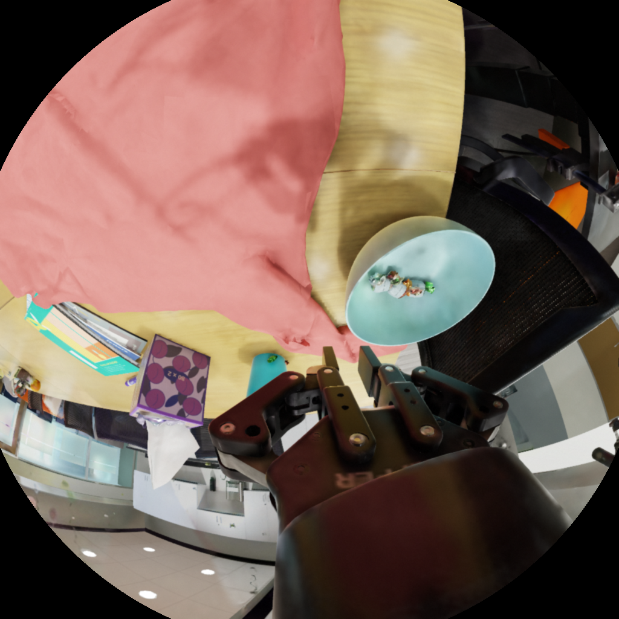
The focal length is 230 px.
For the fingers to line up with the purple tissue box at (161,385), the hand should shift 252 mm left.
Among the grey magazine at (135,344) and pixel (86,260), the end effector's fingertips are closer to pixel (86,260).
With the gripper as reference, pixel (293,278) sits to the left.
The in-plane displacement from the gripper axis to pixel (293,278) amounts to 42 mm left and 49 mm up.
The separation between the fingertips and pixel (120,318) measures 357 mm.
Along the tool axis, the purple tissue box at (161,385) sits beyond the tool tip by 112 mm.
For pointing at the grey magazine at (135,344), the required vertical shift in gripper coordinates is down.
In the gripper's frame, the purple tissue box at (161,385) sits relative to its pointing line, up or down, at 109 mm down.
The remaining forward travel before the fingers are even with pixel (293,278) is 94 mm.
